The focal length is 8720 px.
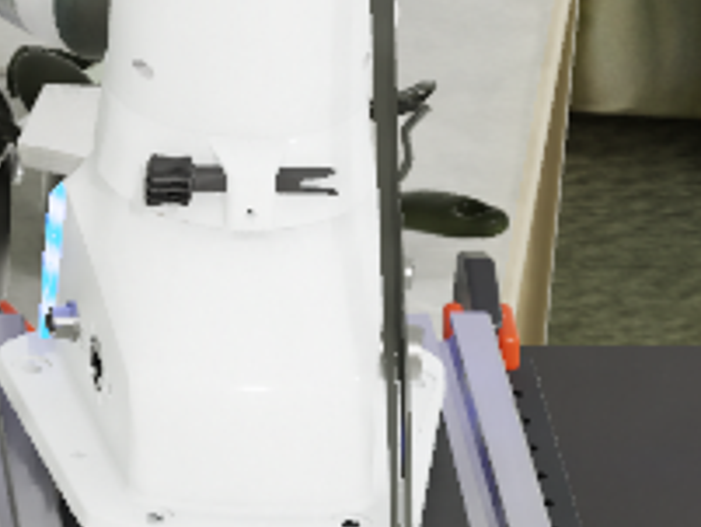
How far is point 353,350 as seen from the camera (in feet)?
11.73

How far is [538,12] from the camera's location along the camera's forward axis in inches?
192.40

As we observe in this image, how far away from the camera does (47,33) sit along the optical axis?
4062 mm

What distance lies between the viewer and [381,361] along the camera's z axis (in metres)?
3.61

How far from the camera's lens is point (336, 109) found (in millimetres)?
3596

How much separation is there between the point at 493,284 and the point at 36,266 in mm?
736

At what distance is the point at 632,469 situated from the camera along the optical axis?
12.482 feet

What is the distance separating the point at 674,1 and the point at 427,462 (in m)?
2.03

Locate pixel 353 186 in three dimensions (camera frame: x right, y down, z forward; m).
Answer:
(0.001, -0.032, 3.606)

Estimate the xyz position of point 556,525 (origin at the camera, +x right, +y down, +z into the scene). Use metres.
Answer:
(0.088, 0.112, 3.727)

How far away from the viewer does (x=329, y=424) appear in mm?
3566

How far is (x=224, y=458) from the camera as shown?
356.2 centimetres

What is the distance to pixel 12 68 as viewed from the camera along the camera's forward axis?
15.324 ft

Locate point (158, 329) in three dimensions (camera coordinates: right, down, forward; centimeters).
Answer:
(-7.9, 2.7, 356.9)
